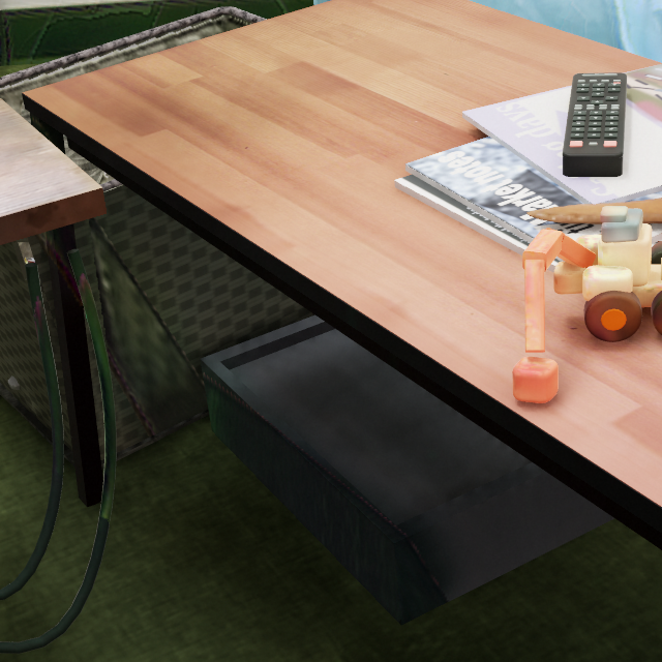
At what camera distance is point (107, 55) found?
70.40 inches

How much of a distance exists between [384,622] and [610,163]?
531 millimetres

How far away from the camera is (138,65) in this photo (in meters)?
1.32

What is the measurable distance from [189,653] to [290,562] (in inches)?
5.93

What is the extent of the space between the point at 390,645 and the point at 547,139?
0.50m

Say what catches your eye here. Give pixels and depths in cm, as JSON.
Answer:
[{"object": "toy excavator", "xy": [614, 295], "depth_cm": 80.2}, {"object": "magazine", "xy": [451, 210], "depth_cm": 97.8}, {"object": "black remote control", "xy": [580, 150], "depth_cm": 98.0}]

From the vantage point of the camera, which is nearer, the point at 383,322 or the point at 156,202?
the point at 383,322

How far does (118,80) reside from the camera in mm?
1291

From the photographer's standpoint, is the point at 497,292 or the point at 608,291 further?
the point at 497,292

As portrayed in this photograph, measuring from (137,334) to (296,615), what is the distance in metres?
0.38

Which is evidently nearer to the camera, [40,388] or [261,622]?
[261,622]

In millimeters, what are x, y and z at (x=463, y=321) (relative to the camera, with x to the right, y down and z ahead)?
(83, -6, 858)

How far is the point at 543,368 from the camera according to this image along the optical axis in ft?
2.50

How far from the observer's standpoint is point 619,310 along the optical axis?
2.644 feet

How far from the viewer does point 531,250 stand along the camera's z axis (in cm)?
77.7

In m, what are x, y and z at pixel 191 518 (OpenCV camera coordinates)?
(-0.148, 0.200, 1.456)

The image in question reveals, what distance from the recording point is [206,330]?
5.140 ft

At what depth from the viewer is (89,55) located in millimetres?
1768
